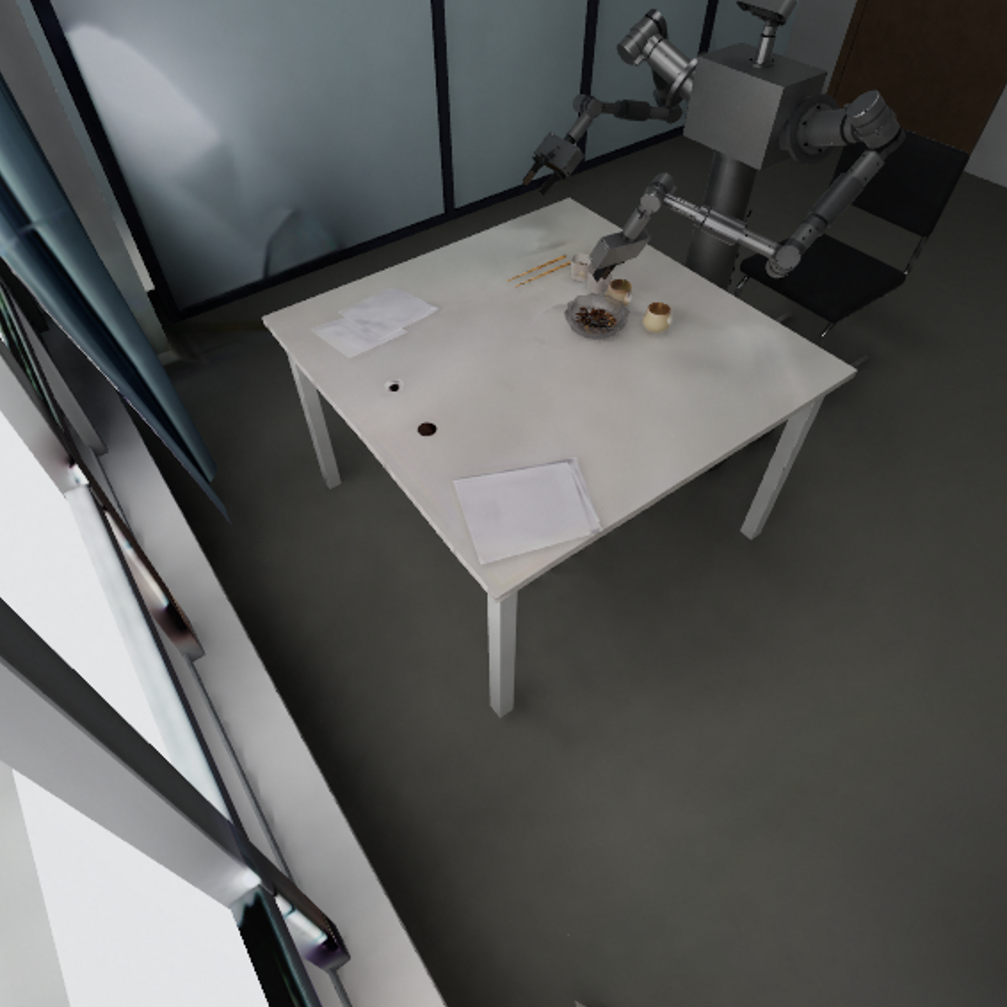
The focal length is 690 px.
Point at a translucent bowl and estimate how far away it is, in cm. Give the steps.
Pixel: (604, 303)
Edge pixels: (564, 316), (628, 316)
Size in the image = 628 - 564 = 64 px
True size ≈ 18.0 cm
Distance from the camera = focal length · true size / size in the image = 690 · 18.0 / 64 = 194.1 cm
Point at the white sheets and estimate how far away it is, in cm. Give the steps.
Pixel: (536, 497)
Edge pixels: (467, 522), (581, 491)
Size in the image = √((581 - 467)² + (522 - 491)²) = 118 px
True size ≈ 27.5 cm
Distance from the camera = focal length · true size / size in the image = 690 · 27.5 / 118 = 160.8 cm
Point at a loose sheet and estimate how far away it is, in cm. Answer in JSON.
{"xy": [399, 303], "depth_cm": 211.9}
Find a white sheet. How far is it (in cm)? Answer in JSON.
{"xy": [338, 335], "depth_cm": 201.8}
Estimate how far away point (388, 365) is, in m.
1.93
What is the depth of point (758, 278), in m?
2.72
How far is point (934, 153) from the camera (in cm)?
241.0
